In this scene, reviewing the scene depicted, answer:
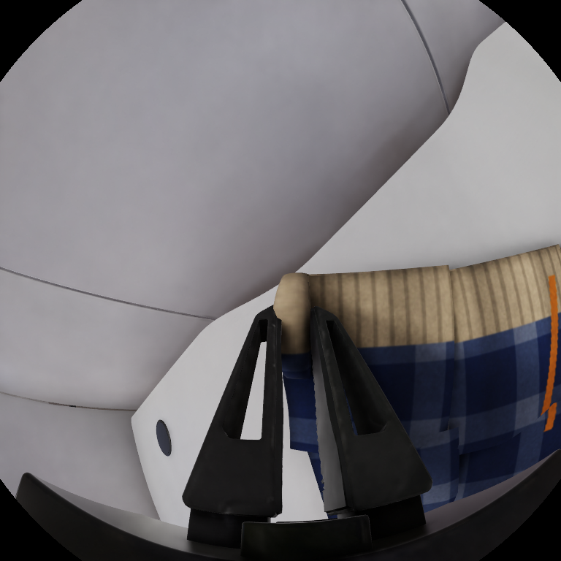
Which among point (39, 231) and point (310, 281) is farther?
point (39, 231)

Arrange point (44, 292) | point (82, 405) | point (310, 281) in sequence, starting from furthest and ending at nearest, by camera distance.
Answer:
point (82, 405) → point (44, 292) → point (310, 281)

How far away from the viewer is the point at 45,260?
145 millimetres

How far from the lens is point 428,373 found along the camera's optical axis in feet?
0.257

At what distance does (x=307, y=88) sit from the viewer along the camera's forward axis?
0.132m

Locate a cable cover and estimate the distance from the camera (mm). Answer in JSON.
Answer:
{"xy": [167, 444], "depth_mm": 252}

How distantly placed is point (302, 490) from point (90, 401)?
498 millimetres

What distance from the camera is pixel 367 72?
0.419ft

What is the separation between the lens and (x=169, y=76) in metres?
0.096

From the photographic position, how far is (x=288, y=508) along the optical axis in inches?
4.87

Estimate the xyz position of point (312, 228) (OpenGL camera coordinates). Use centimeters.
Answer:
(3.5, 5.7, -25.2)

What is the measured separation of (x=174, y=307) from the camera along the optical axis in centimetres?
27.2

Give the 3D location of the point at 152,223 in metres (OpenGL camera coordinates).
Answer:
(-0.108, 0.048, -0.175)

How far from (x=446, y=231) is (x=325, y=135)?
0.406 feet

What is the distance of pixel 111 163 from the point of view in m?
0.123

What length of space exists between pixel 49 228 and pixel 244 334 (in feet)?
0.655

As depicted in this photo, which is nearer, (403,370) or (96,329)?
(403,370)

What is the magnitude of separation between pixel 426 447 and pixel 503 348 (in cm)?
5.4
